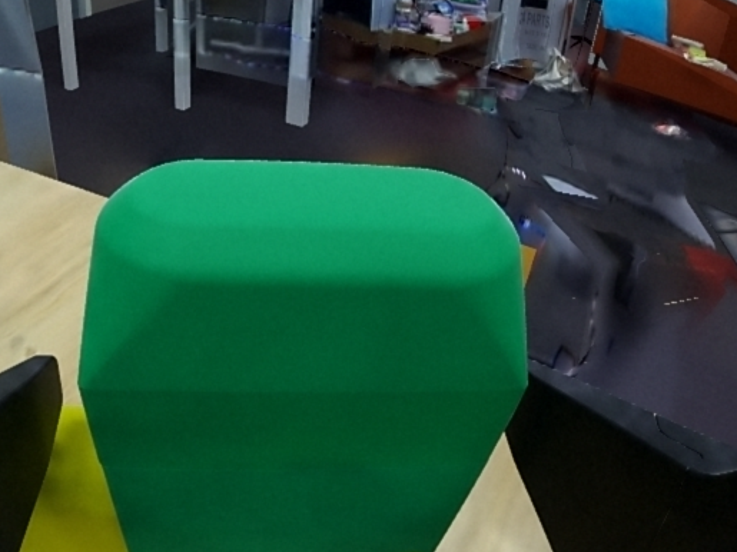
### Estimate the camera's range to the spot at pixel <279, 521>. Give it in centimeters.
Roughly 9.8 centimetres from the viewpoint.

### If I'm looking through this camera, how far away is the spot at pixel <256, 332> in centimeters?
Somewhere near 7.1 centimetres.

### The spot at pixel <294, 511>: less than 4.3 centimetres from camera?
Nope

